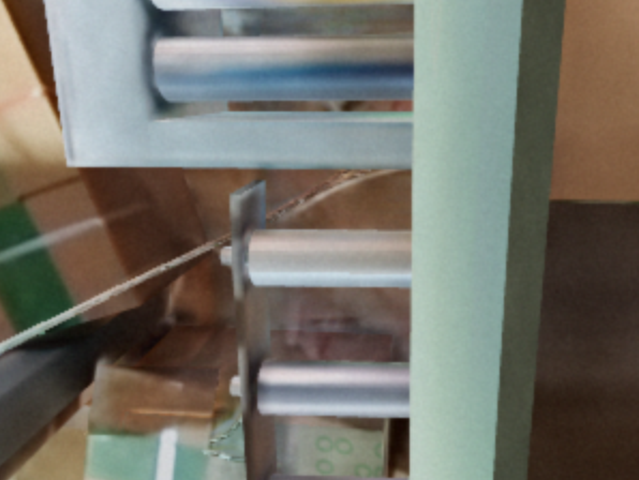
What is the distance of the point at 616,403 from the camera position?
0.15m

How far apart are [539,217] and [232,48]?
234mm

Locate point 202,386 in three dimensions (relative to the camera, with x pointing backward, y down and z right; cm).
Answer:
(-82.1, 20.6, -15.7)

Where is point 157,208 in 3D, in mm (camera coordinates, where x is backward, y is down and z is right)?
(-912, -51, -245)

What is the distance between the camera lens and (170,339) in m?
1.06

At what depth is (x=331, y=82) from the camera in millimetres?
239

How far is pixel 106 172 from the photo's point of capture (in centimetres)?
80.5

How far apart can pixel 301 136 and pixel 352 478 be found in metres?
0.19

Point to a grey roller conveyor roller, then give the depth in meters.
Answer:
(273,391), 0.279 meters

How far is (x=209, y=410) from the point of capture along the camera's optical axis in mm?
830

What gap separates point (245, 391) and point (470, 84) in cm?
26.2

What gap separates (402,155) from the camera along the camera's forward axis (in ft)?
0.79

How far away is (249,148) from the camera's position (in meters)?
0.25

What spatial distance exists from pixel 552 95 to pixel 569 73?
0.06m

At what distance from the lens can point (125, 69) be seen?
253mm
